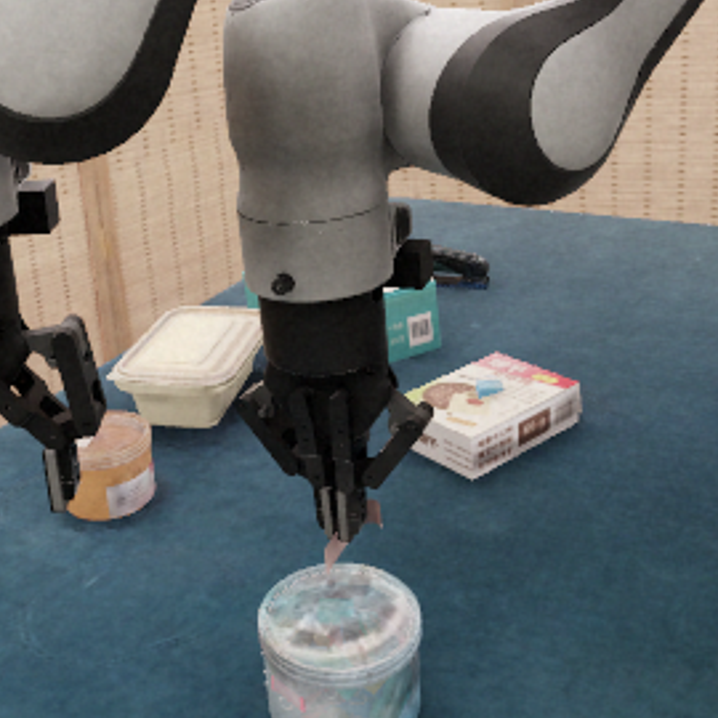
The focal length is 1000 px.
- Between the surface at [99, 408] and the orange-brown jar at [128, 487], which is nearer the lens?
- the surface at [99, 408]
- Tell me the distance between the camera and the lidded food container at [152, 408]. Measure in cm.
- 100.5 cm
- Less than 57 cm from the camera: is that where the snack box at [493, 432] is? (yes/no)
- no
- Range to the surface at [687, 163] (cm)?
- 191.3 cm
